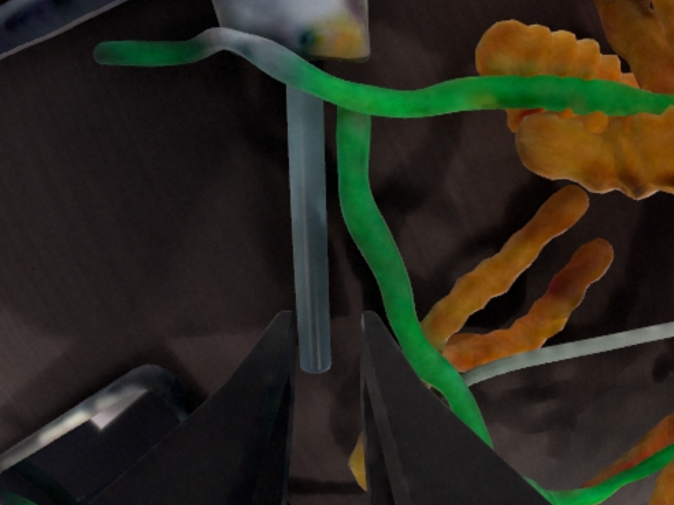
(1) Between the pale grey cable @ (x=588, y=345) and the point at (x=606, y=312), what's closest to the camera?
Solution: pale grey cable @ (x=588, y=345)
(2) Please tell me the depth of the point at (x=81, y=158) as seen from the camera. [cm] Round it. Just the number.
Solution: 10
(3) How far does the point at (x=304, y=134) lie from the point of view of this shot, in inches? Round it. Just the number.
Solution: 4
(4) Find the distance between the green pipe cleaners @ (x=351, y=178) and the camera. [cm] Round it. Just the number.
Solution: 9
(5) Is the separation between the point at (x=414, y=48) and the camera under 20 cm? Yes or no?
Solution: Yes.
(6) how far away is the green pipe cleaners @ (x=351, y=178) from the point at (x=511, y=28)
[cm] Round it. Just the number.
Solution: 4
